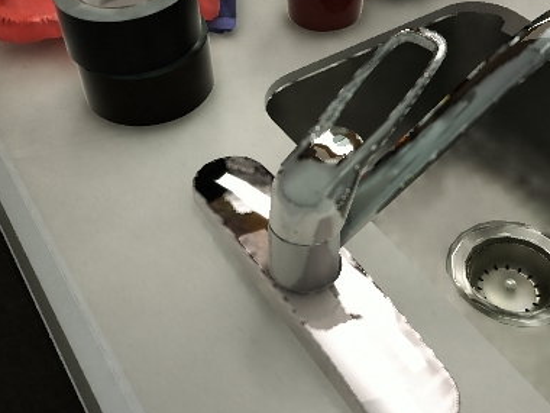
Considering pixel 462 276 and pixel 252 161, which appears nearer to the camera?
pixel 252 161

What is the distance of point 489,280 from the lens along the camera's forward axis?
0.70 meters

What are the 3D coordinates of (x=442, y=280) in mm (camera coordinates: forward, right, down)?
(668, 150, 66)

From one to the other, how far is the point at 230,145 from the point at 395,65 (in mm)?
219

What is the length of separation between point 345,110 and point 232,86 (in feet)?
0.44

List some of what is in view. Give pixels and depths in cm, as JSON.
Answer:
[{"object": "silver faucet spout", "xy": [459, 107], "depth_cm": 43.2}, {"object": "faucet handle", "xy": [335, 160], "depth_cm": 40.5}, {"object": "black tape rolls", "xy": [191, 81], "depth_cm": 58.3}, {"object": "sink drain strainer", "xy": [497, 271], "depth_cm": 70.9}]

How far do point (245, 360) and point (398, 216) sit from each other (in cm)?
31.7

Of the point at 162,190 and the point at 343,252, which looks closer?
the point at 343,252

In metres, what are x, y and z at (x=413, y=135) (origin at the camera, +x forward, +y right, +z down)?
(0.443, 0.083, -0.043)

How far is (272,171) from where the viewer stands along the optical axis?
0.55 metres

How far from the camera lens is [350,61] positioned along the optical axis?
66.7cm

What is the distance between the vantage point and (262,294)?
47.9cm

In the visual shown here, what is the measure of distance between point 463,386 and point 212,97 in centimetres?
31.4

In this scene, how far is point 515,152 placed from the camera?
0.76m

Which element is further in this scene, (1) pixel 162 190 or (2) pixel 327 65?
(2) pixel 327 65

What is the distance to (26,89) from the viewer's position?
0.63 m

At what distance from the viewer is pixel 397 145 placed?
0.45 m

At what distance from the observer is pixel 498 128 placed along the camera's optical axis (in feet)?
2.53
